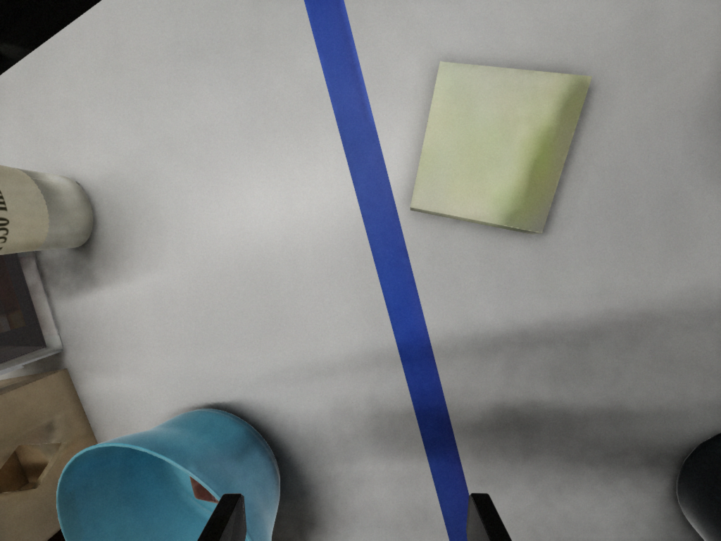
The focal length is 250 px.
How far is the spot at pixel <25, 374> from where the picture was taken?
10.8 in
I need to know which of the spot at pixel <621, 48> and the spot at pixel <276, 395> is farther from the camera.
the spot at pixel <276, 395>
Camera-to-spot at pixel <491, 77> range?
5.2 in
Roughly how far is the spot at pixel <170, 347> from the spot at pixel <621, 48> in the actual scene?
14.6 in
depth check: the spot at pixel <660, 63> vs the spot at pixel <170, 347>, which is farther
the spot at pixel <170, 347>
Checking: how far is the spot at pixel <507, 186> from my camera right now?
5.4 in
Please estimate how far the spot at pixel <660, 63> lies from the spot at pixel <507, 186>.
3.6 in
